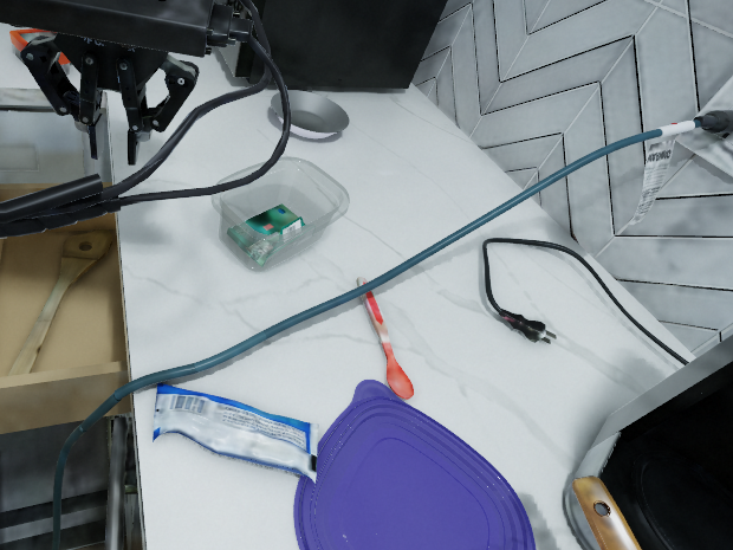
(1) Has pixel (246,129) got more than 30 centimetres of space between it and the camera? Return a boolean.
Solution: True
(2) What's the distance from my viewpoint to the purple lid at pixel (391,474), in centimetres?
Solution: Approximately 42.6 centimetres
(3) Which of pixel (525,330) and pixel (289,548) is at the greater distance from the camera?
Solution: Pixel (525,330)
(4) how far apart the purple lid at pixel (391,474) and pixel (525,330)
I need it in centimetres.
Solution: Approximately 24.6 centimetres
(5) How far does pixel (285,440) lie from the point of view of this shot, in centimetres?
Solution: Approximately 39.0 centimetres
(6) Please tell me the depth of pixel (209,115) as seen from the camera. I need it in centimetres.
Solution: Approximately 67.6 centimetres
